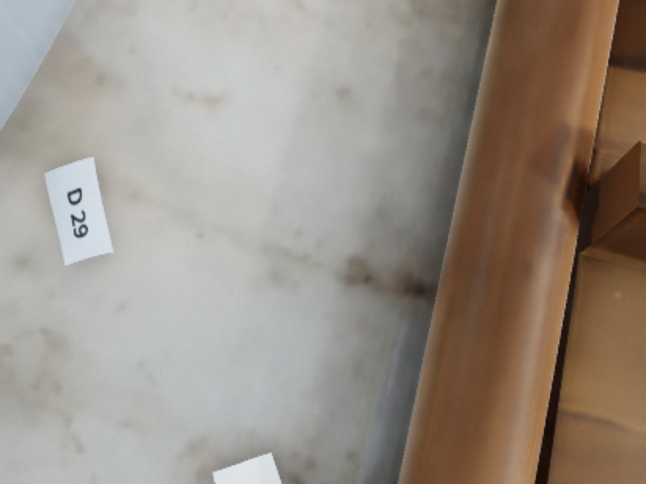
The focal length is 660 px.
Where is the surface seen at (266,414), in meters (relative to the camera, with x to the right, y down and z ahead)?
(-0.020, 0.061, 0.234)

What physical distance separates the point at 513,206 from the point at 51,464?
178mm

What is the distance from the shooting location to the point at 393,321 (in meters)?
0.242

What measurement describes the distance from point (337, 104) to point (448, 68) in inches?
1.77

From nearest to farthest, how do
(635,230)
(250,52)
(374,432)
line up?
(635,230), (374,432), (250,52)

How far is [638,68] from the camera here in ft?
0.786

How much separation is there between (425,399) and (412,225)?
0.069 m

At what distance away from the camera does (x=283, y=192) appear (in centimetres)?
24.8

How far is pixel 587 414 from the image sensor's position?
0.205 meters

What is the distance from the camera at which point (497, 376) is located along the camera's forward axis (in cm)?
19.4

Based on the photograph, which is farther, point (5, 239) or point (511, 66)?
point (5, 239)

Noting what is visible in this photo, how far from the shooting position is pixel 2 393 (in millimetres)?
229

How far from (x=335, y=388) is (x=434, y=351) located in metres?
0.045

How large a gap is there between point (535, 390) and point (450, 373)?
2.4cm

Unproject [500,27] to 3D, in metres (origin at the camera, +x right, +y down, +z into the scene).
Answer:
(0.059, -0.072, 0.230)

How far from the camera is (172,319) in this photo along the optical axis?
0.237 metres

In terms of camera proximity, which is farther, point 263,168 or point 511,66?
point 263,168

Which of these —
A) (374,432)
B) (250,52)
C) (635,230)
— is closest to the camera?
(635,230)

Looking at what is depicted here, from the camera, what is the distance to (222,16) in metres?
0.259

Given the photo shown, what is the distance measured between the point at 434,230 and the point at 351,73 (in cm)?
6.8

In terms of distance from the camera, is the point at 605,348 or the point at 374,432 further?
the point at 374,432

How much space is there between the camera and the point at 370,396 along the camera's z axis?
23.7cm

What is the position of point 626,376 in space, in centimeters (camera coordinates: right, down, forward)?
(9.1, 4.1, 20.9)
